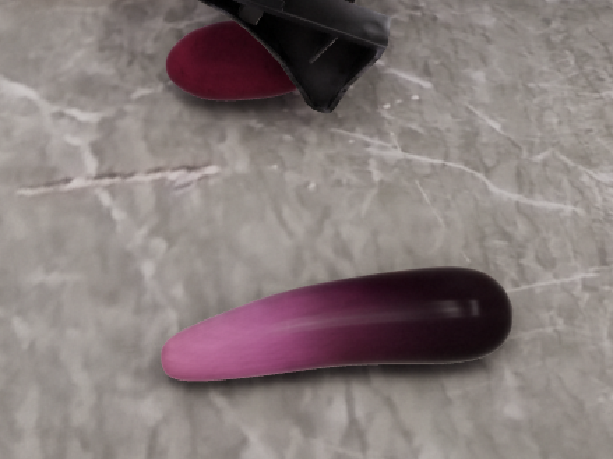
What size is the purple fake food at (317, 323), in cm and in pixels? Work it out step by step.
Physical span ~ 15.3 cm
Opposite edges: (173, 334), (513, 309)
Apparent span = sqrt((513 - 173)**2 + (334 - 309)**2) = 341 px
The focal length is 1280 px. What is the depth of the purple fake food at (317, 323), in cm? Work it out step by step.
Distance from the camera = focal length * physical span / apparent span = 1280 * 15.3 / 341 = 57.4 cm
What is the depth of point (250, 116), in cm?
67.2
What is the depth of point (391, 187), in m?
0.639
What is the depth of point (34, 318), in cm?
61.8
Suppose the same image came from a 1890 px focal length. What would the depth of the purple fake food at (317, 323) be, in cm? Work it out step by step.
Distance from the camera = focal length * physical span / apparent span = 1890 * 15.3 / 341 = 84.8 cm
